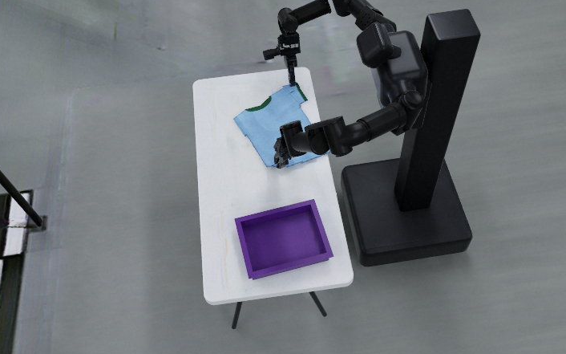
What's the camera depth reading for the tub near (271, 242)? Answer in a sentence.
The distance from the camera to the tub near (271, 242) is 231 centimetres.
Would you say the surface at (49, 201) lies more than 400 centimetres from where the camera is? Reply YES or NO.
NO
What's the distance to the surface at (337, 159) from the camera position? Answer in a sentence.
By my estimate, the surface at (337, 159) is 347 centimetres from the camera.
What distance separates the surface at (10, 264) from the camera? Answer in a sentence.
The surface at (10, 264) sits 317 centimetres from the camera.
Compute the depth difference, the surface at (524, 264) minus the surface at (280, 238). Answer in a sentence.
Compared with the surface at (280, 238), the surface at (524, 264) is farther from the lens by 70 centimetres.
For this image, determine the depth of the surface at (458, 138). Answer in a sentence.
From the lens, the surface at (458, 138) is about 351 centimetres away.
